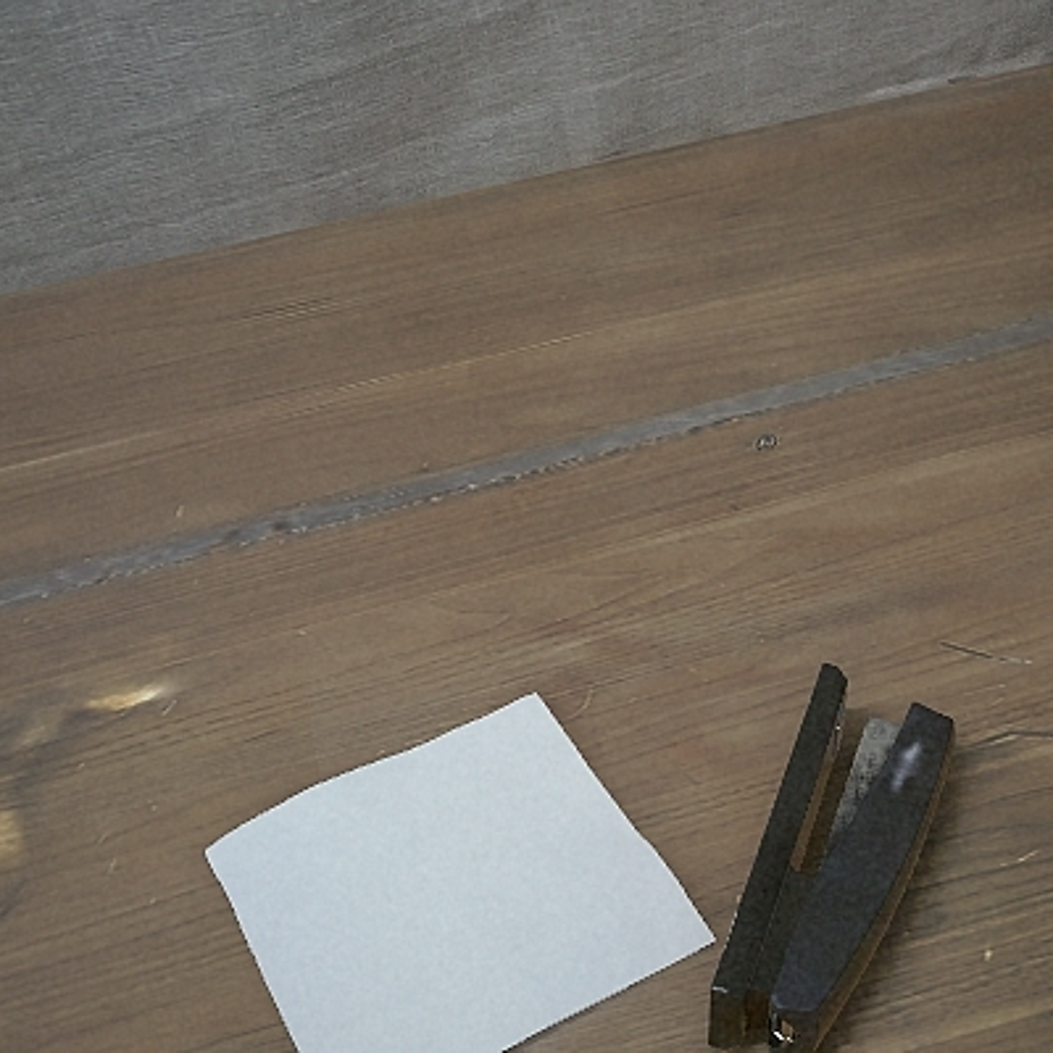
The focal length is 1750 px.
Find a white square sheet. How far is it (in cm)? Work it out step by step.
Pixel: (469, 838)
Opposite edges: (270, 989), (620, 808)
Size in pixels = √((620 − 270)² + (989 − 808)²) = 394 px
Physical size ≈ 14.8 cm
Distance from the camera = focal length × physical size / size in pixels = 1750 × 14.8 / 394 = 65.7 cm
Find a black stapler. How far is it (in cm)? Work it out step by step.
Pixel: (877, 822)
Opposite edges: (758, 851), (900, 899)
Size in pixels = √((900 − 758)² + (899 − 851)²) = 150 px
Physical size ≈ 5.4 cm
Distance from the camera = focal length × physical size / size in pixels = 1750 × 5.4 / 150 = 63.0 cm
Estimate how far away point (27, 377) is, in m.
0.958
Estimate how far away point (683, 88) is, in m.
1.056
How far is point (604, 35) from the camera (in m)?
1.021
